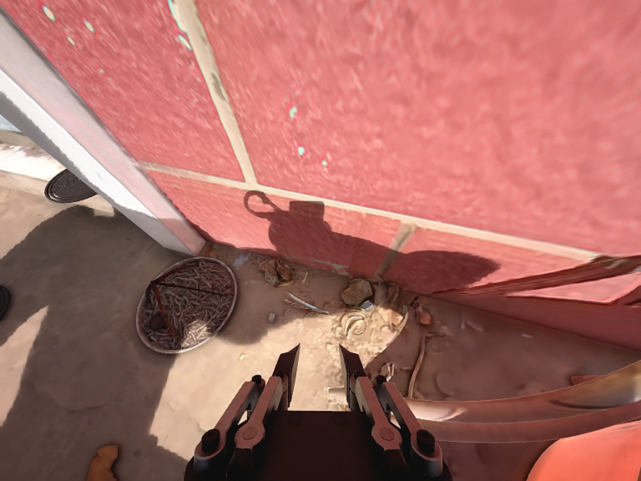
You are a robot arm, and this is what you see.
- Work out whether the point at (415, 205) or the brown dry leaf seen at (104, 459) is the more distant one.
- the brown dry leaf seen at (104, 459)
- Check which of the point at (461, 128) and the point at (177, 209) is farther from the camera.
- the point at (177, 209)
- quick check: the point at (613, 331) or the point at (485, 163) closer to cam?
- the point at (485, 163)
- Next, the distance between the point at (55, 16) and the brown dry leaf seen at (104, 459). [cm]
- around 45.4 centimetres
- Estimate how far from the lens the point at (343, 221) is. [cm]
- around 25.1 centimetres
- Estimate the distance between the camera and the point at (55, 16). [cm]
- around 14.6 centimetres
